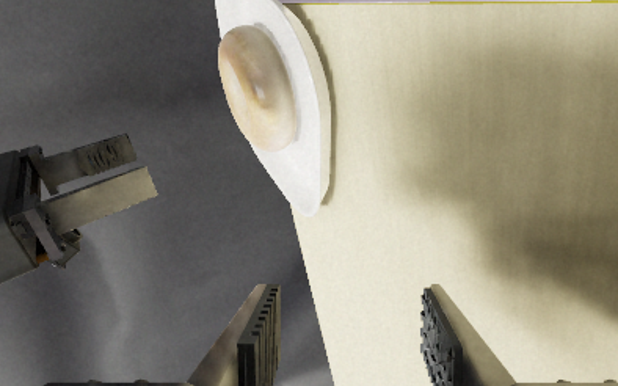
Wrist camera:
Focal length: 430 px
From where the picture was taken, point column 477, row 377 is about 8.6cm away.
When point column 549, row 256 and the white plate at column 281, row 25 are compared by distance to the camera, the closer is point column 549, row 256.
The segment joining the brown donut at column 250, row 65 and the white plate at column 281, row 25 has a length of 2.8cm.
The distance between the camera and the brown donut at column 250, row 65 comes out to 24.8cm.
The z-distance from the camera to point column 399, row 356 is 28.0cm.
From where the picture was taken, point column 327, row 313 is about 39.9cm away.
Along the camera's viewing axis, point column 494, row 193 is 14.4cm out.
